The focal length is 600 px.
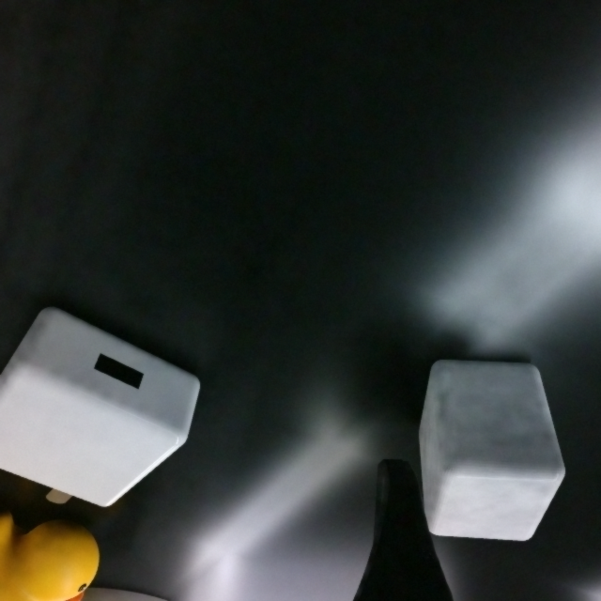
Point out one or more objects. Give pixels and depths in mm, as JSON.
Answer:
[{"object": "white cube", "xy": [502, 480], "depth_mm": 133}, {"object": "white charger", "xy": [90, 447], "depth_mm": 158}]

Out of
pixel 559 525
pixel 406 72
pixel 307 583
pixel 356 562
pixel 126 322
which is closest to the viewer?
pixel 406 72

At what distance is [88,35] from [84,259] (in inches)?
2.16

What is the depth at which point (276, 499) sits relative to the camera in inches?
8.60

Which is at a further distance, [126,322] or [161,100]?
[126,322]

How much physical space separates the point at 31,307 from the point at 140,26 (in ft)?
0.276

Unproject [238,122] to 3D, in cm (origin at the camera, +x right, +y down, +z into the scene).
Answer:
(-1.2, -3.4, 11.5)

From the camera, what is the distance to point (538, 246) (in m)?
0.130

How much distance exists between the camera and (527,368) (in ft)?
0.498

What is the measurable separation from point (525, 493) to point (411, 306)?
5.0cm

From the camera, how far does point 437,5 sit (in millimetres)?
98

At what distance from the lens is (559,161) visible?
116mm

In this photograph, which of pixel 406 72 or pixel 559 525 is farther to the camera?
pixel 559 525

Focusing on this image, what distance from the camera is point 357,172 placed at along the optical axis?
121 mm

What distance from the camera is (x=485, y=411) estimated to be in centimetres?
14.3

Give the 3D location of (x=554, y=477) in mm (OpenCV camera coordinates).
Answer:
(56, 39, 132)

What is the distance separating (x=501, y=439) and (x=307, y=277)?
5.8 centimetres

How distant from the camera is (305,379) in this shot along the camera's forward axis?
0.169m
